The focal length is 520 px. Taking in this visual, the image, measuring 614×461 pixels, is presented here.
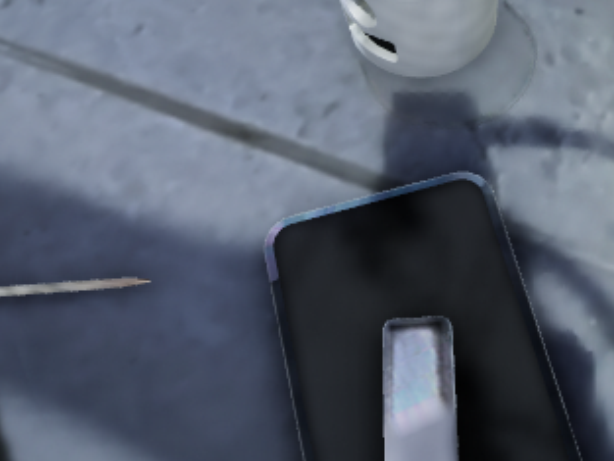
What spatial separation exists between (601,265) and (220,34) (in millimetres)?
169

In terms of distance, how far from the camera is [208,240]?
0.649ft

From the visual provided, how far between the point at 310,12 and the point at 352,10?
0.121 ft

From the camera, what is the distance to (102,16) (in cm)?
24.6

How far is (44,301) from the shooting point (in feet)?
0.681

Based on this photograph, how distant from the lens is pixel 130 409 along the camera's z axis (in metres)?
0.185

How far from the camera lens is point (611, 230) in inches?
6.07

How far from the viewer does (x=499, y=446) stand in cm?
13.5

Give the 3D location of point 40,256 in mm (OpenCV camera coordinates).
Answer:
(-81, 10, 214)

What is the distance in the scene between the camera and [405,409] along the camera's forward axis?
137mm

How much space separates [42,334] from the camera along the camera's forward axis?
203mm

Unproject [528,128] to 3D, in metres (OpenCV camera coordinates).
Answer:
(0.081, -0.038, 0.176)

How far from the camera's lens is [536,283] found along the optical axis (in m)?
0.157

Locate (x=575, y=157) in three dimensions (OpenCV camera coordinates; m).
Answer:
(0.095, -0.027, 0.167)
